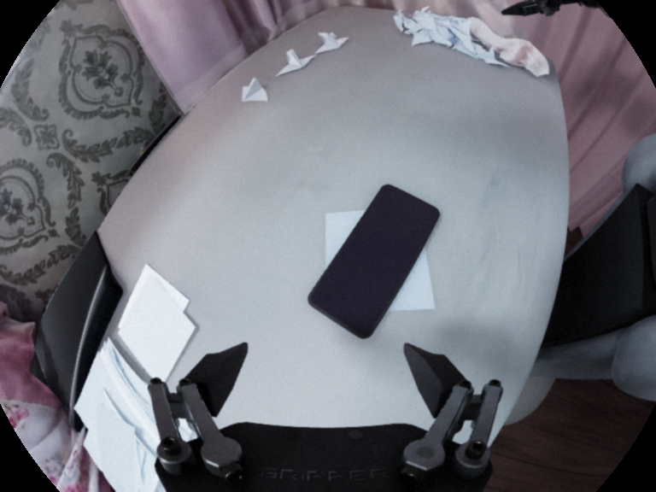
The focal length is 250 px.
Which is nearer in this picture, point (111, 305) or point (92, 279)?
point (111, 305)

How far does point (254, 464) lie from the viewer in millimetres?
47

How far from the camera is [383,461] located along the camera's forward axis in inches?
1.93

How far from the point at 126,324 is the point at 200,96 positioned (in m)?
0.47

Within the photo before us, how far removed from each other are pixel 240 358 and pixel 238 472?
96mm

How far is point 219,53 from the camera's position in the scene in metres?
0.40

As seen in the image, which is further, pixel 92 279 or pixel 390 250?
pixel 92 279

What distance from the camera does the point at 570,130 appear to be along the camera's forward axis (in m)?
0.51

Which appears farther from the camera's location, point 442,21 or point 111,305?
point 442,21

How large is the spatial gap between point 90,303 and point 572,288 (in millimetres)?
757

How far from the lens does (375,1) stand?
0.53 metres

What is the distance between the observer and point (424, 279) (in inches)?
8.89

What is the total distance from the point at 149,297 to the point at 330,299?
0.790 feet

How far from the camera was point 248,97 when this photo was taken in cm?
38.0

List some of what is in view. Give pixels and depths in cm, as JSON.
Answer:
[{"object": "white paper", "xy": [425, 21], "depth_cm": 35.7}, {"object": "black phone", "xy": [385, 230], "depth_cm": 24.1}]

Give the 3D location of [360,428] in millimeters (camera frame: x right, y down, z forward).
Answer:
(10, 57, 64)

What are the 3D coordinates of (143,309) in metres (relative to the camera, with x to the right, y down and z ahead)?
(-0.244, 0.084, 0.261)

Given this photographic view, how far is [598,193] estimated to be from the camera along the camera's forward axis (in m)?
0.60
